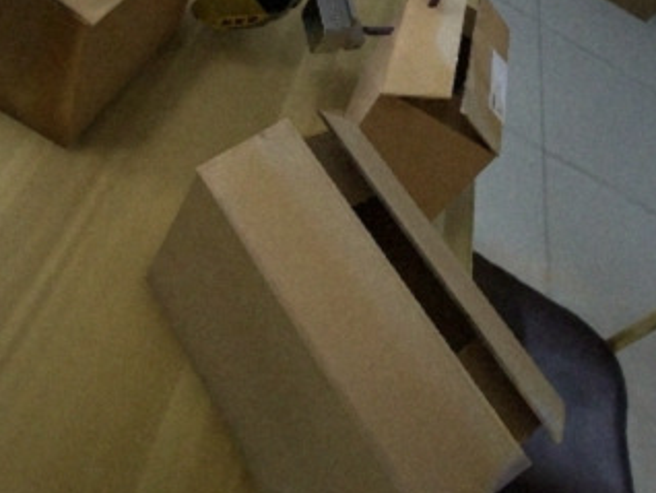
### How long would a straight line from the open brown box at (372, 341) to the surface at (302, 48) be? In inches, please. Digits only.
14.9

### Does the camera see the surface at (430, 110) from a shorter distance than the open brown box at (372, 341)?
No

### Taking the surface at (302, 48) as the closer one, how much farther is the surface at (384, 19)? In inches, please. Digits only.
3.4

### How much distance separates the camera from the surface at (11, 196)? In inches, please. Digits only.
14.5

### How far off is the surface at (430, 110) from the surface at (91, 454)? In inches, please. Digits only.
11.6

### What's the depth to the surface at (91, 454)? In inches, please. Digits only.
13.0

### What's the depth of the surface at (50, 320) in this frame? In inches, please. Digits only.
13.7

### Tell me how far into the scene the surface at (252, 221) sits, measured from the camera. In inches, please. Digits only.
11.0

